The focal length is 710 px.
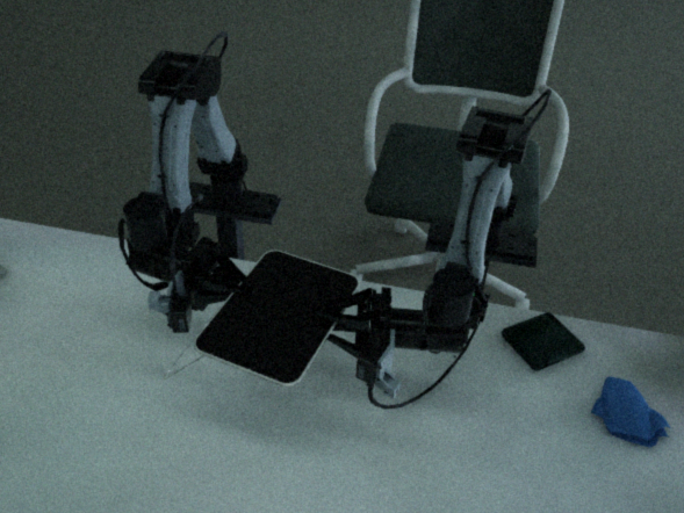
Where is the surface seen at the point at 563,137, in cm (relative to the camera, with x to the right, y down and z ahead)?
(60.2, -32.3, 195.7)

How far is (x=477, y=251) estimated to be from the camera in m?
1.021

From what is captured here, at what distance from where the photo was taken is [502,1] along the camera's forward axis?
209.1cm

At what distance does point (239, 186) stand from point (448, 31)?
104.9 centimetres

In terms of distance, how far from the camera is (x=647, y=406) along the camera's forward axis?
1.098 m

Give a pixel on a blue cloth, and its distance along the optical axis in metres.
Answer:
[631, 417], 1.081 metres

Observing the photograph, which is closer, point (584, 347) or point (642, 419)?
point (642, 419)

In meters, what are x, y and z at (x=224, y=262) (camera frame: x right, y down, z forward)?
(-0.177, 0.010, 1.071)

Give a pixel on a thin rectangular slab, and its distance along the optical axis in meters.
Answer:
[256, 332], 0.991 meters

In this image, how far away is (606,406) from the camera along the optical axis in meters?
1.109

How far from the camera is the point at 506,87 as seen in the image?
7.282ft

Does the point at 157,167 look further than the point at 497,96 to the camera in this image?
No

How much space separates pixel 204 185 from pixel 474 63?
1089 mm

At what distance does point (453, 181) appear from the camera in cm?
208.6

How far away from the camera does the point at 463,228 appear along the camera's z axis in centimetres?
101.8

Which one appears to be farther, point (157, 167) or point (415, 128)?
point (415, 128)

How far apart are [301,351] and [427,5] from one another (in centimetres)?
147.9

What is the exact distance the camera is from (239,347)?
97.0 centimetres

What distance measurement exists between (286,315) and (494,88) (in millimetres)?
1467
